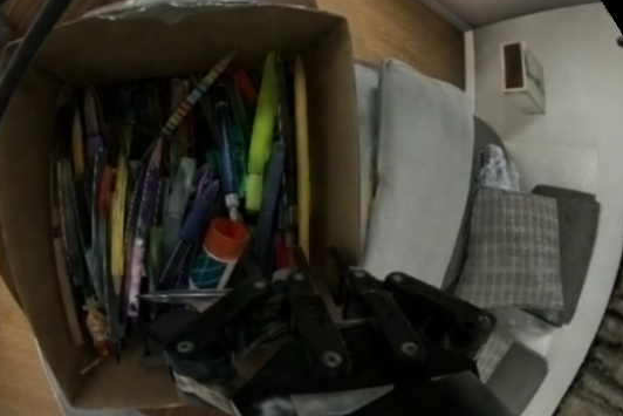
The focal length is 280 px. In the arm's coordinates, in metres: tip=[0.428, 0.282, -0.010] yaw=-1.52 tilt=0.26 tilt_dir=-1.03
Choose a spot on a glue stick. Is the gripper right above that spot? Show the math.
Glue stick: at (209, 274)
Where the gripper would land: (304, 254)
Offset right in the image ≈ -0.063 m
Offset up in the image ≈ -0.013 m
Image right, in the arm's axes = (cos(yaw), sin(yaw)) = (cos(-1.52), sin(-1.52)) = (0.051, -0.999)
Image up, in the arm's axes = (-sin(yaw), cos(yaw)) = (0.999, 0.051)
Move = offset right × image right + offset up × image up = -0.063 × (0.051, -0.999) + (-0.013) × (0.999, 0.051) = (-0.016, 0.062) m
Goal = tip + move = (0.428, 0.282) + (-0.016, 0.062) = (0.412, 0.344) m
Distance to move = √((-0.016)² + 0.062²) = 0.064 m
Lined up (within 0.02 m)? 0.064 ≥ 0.02, so no
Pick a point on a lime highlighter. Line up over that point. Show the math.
Lime highlighter: at (260, 127)
Where the gripper would land: (304, 254)
Offset right in the image ≈ -0.026 m
Offset up in the image ≈ 0.085 m
Image right, in the arm's axes = (cos(yaw), sin(yaw)) = (cos(-1.52), sin(-1.52)) = (0.051, -0.999)
Image up, in the arm's axes = (-sin(yaw), cos(yaw)) = (0.999, 0.051)
Move = offset right × image right + offset up × image up = -0.026 × (0.051, -0.999) + 0.085 × (0.999, 0.051) = (0.084, 0.030) m
Goal = tip + move = (0.428, 0.282) + (0.084, 0.030) = (0.512, 0.312) m
Distance to move = √(0.084² + 0.030²) = 0.089 m
Lined up already (within 0.02 m)? 0.089 ≥ 0.02, so no
